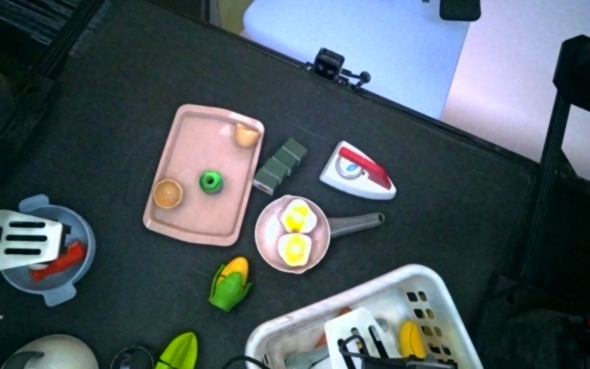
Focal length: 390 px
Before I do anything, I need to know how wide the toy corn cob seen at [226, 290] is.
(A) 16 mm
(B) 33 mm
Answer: (B) 33 mm
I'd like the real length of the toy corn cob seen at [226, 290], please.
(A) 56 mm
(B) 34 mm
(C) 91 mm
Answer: (A) 56 mm
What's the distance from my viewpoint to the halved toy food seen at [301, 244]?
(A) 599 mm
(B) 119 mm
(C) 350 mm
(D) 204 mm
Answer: (A) 599 mm
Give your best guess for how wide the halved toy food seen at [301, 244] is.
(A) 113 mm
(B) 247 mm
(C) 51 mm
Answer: (C) 51 mm
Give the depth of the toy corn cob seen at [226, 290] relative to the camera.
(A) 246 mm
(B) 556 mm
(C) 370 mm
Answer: (B) 556 mm
